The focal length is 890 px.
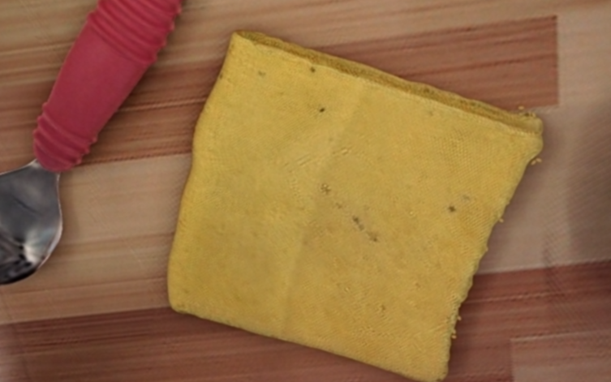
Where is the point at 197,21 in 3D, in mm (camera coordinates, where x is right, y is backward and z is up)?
(-33, -278, 52)

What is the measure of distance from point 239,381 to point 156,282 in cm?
5.2

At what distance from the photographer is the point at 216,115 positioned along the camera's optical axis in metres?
0.277

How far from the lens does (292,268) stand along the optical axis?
0.301m

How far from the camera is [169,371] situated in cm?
33.9

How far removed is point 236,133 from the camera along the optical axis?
10.98 inches

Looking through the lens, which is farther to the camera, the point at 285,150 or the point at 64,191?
the point at 64,191

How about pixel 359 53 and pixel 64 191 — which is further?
pixel 64 191

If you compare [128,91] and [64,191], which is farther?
[64,191]

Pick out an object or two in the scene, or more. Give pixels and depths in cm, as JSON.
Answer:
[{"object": "spoon", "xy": [139, 15], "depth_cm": 26.5}, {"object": "yellow cloth", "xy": [367, 176], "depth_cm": 28.4}]

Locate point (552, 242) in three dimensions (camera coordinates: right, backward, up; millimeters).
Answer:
(86, -304, -18)

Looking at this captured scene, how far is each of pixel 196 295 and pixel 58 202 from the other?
0.057 metres

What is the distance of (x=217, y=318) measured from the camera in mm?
313

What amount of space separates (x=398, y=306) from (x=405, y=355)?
0.072 feet

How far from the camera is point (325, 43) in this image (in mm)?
278

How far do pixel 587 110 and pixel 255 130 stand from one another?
106mm

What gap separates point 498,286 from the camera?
1.026 ft

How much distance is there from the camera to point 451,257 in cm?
29.7
